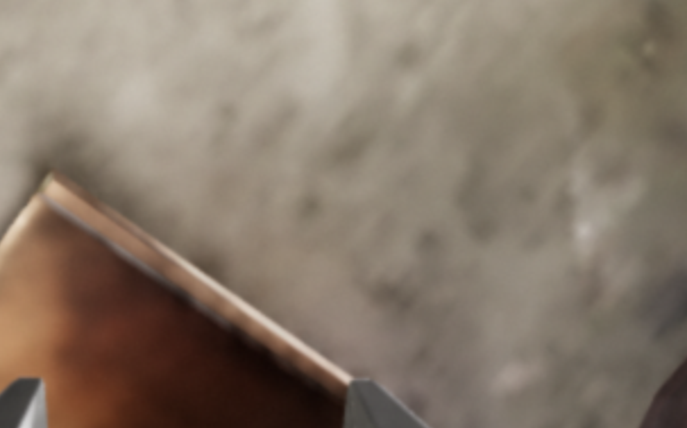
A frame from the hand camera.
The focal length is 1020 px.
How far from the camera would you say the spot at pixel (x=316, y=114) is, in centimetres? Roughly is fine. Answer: The camera is 26 centimetres from the spot at pixel (x=316, y=114).
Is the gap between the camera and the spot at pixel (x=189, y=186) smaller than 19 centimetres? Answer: No
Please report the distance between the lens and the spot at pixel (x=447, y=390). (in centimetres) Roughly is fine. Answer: 28 centimetres or so.
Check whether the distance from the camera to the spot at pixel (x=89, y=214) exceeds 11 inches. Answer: No
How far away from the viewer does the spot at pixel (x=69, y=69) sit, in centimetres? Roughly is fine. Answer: The spot at pixel (x=69, y=69) sits about 24 centimetres away.
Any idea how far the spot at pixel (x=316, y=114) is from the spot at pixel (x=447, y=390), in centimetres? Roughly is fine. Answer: Around 8 centimetres.
